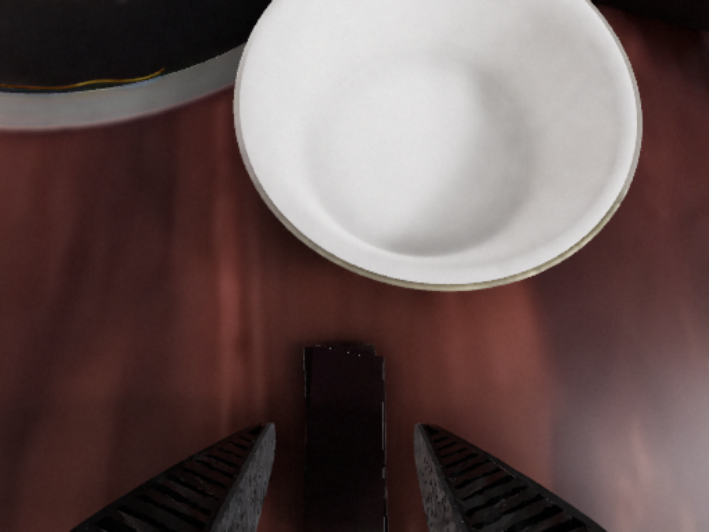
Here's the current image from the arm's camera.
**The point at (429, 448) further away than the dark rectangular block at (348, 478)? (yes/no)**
no

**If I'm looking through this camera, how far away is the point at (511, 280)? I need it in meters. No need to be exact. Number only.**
0.09

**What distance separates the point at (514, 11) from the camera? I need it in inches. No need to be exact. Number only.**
5

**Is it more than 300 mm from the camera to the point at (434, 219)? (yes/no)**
no

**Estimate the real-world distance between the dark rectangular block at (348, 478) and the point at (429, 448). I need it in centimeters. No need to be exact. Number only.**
4

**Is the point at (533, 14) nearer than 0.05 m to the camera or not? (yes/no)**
no

